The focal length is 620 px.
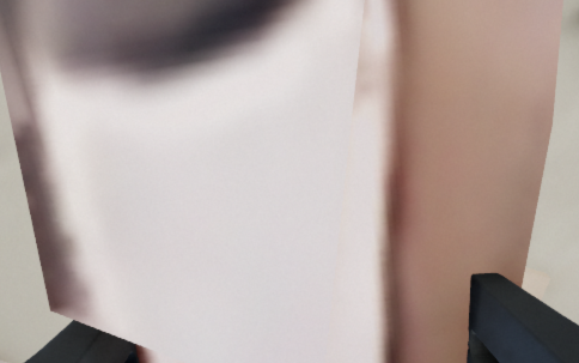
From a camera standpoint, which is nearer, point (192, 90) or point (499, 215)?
point (192, 90)

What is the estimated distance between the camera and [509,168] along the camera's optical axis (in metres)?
0.096

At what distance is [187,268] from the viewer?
8.0 centimetres

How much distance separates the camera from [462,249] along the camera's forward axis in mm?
101

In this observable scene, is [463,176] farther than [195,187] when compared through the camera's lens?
Yes

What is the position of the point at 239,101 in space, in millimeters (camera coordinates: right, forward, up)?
(-6, 72, 9)

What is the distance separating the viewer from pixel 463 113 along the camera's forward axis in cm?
9.3

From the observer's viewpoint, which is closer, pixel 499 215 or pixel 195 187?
pixel 195 187

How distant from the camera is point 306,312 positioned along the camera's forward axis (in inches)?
3.25

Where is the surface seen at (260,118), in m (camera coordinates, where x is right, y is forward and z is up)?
(-0.003, 0.073, 0.008)

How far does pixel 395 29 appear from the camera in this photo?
0.289ft

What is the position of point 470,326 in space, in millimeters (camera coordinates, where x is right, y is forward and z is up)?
(30, 104, -24)

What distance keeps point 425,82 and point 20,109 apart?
55mm

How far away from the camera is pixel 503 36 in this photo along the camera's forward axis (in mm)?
89

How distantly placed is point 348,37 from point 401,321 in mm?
54

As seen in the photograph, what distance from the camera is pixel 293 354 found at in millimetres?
85

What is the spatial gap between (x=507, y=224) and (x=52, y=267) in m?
0.068

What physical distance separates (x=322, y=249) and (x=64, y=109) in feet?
0.118

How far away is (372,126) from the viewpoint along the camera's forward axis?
0.306 ft
